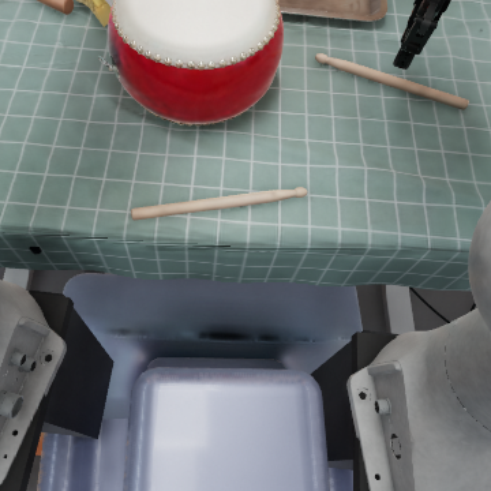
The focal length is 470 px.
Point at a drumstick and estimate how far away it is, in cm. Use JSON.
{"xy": [352, 68], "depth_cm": 72.0}
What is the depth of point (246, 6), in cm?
59.8
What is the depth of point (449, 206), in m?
0.626
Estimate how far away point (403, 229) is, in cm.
60.9
